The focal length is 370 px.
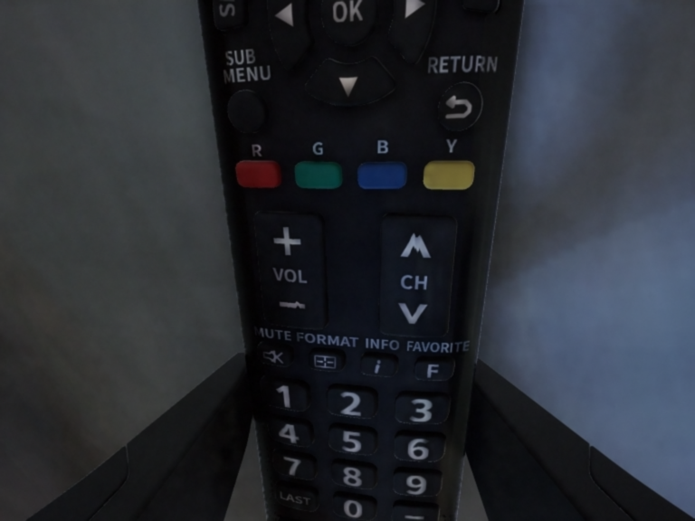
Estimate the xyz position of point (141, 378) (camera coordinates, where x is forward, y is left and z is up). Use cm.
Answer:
(15.2, 8.4, -4.8)

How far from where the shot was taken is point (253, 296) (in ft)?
0.244

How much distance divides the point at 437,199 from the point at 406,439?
5.1 cm

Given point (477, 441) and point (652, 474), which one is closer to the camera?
point (477, 441)

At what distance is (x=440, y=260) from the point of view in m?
0.064

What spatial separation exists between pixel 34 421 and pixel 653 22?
0.892ft

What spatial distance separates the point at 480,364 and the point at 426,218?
0.139 ft

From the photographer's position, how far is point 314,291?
0.070 metres

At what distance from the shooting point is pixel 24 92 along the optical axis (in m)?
0.116

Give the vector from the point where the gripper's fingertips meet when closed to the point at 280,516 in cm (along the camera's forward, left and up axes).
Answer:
(0.2, 1.7, -3.9)

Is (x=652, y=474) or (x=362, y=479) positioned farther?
(x=652, y=474)

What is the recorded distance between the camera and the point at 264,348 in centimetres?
7.7

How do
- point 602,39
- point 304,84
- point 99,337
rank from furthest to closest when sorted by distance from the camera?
1. point 99,337
2. point 602,39
3. point 304,84

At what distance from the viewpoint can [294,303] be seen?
0.234 feet

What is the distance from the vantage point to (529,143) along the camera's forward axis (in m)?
0.088

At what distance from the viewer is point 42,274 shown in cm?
14.4

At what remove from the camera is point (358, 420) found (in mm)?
80

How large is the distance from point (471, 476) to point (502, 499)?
0.070m

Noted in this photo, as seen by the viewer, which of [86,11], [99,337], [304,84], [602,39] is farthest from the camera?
[99,337]

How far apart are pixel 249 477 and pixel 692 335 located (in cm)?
16.2

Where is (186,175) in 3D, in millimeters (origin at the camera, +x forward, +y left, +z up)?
(113, 49, 26)

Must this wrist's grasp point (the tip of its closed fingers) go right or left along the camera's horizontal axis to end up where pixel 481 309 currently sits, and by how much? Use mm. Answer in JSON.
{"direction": "right", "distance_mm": 25}

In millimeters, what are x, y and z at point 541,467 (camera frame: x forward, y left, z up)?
(56, -29, -31)

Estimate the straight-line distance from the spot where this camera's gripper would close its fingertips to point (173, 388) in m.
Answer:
0.092

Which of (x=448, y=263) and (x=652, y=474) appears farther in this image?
(x=652, y=474)

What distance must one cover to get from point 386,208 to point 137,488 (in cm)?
5.5

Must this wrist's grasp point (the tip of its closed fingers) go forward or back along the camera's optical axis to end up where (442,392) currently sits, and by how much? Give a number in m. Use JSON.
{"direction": "back", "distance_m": 0.021}
